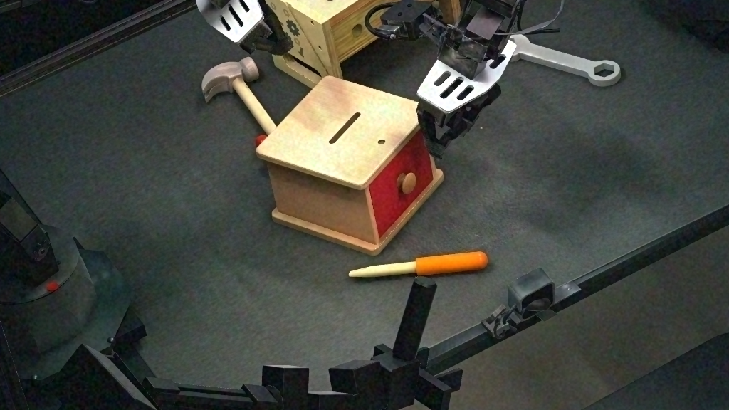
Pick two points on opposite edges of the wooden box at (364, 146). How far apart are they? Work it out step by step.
True size ≈ 19.7 cm
Endpoints: (293, 228), (407, 98)
Size in the image = √((407 − 293)² + (228 − 98)²) = 173 px
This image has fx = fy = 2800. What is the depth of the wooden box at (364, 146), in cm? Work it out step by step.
Distance from the camera = focal length × true size / size in the image = 2800 × 19.7 / 173 = 318.8 cm
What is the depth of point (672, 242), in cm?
309.2
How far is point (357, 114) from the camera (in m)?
3.16
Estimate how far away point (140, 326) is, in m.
3.06
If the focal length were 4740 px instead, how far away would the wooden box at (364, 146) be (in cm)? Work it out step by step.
Distance from the camera = focal length × true size / size in the image = 4740 × 19.7 / 173 = 539.8 cm
